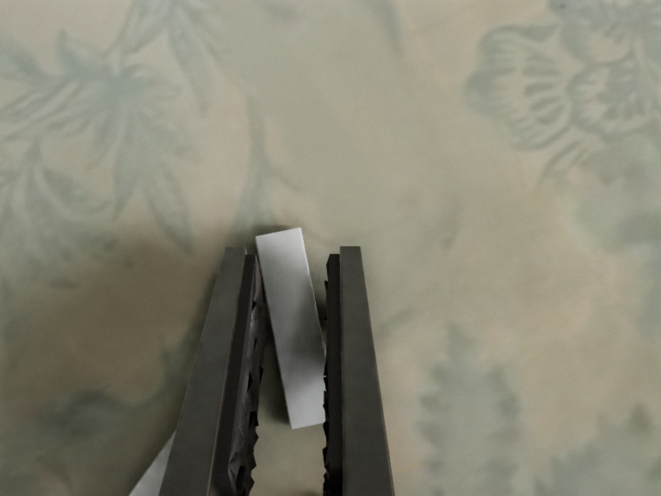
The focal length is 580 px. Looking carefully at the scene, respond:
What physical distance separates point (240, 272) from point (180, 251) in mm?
31

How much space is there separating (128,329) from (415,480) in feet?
0.237

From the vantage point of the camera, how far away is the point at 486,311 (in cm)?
13.1

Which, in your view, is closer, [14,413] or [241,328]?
[241,328]

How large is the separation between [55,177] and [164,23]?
4.5 cm

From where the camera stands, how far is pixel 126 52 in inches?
5.49

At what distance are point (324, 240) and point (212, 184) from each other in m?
0.030

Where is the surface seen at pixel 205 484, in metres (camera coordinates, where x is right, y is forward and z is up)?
(-0.017, 0.079, -0.032)

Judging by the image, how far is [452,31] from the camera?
14.0 cm

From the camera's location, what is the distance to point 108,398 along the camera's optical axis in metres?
0.129

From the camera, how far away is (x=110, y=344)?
13.0 cm

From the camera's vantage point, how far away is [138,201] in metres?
0.135

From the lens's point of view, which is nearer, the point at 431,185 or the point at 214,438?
the point at 214,438

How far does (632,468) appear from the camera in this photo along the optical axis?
127mm

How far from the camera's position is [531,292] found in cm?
13.2

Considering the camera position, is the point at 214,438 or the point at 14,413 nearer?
the point at 214,438

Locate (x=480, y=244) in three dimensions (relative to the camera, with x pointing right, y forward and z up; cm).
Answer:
(3.5, 13.3, 0.1)
